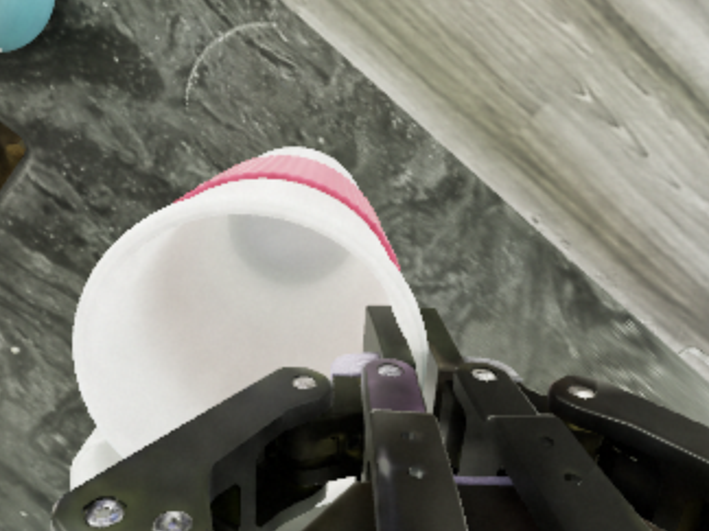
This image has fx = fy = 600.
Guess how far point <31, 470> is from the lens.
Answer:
47.0 centimetres.
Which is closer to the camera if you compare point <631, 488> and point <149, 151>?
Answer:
Point <631, 488>.
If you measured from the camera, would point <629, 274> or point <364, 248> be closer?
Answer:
Point <364, 248>.
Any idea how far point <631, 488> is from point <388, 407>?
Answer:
5.3 centimetres.
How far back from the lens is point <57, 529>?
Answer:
7.9 centimetres.
